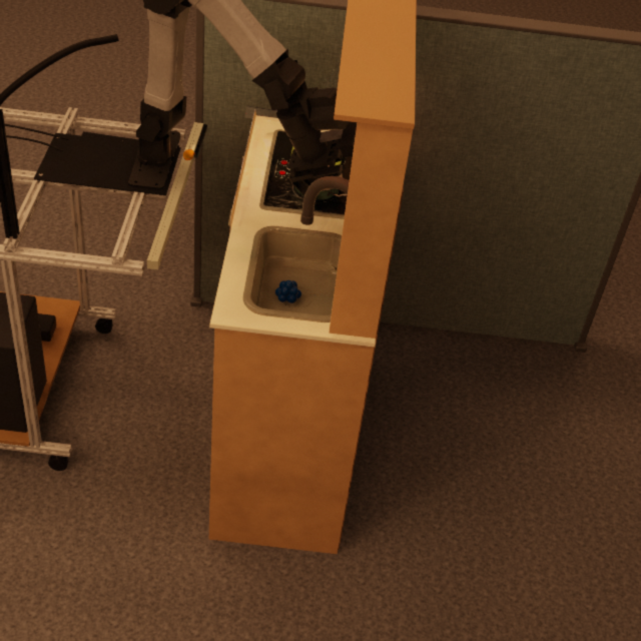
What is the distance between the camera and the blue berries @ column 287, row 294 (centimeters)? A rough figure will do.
186 cm from the camera.

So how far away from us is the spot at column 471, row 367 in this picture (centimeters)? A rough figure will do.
The camera is 262 cm from the spot at column 471, row 367.

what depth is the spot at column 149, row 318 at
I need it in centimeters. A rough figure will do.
Its depth is about 264 cm.

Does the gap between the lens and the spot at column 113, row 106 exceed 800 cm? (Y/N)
N.

